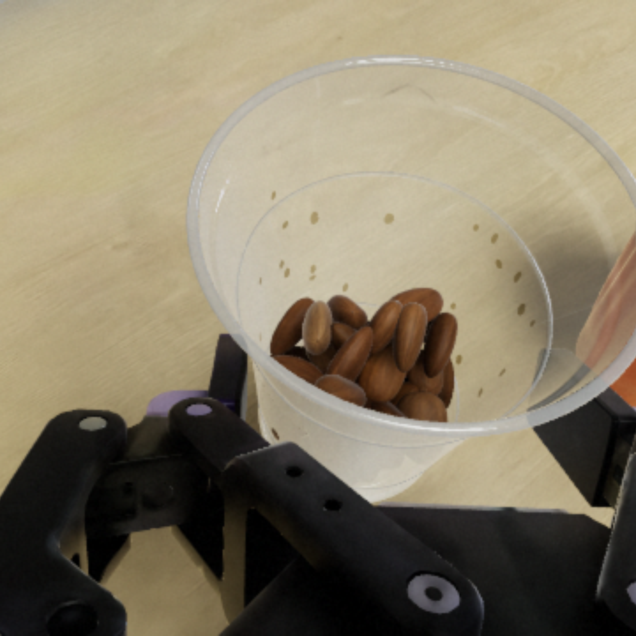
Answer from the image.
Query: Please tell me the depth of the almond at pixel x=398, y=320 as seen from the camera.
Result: 19.3 centimeters or so.
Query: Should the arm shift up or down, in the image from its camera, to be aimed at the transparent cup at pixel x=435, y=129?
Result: Shift up, then it points at the transparent cup at pixel x=435, y=129.
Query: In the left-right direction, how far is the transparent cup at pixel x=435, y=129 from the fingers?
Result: My estimate is 1.3 centimeters right.
